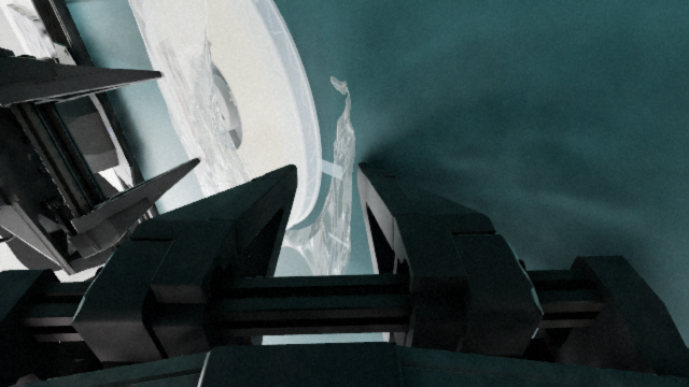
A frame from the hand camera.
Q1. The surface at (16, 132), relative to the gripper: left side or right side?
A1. left

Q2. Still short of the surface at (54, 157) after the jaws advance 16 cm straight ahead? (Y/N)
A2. N

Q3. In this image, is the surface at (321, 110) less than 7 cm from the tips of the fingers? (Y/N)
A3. Y

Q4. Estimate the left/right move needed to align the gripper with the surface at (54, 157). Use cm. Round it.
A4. 18 cm to the left

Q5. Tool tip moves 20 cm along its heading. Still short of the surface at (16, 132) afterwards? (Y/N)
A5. N

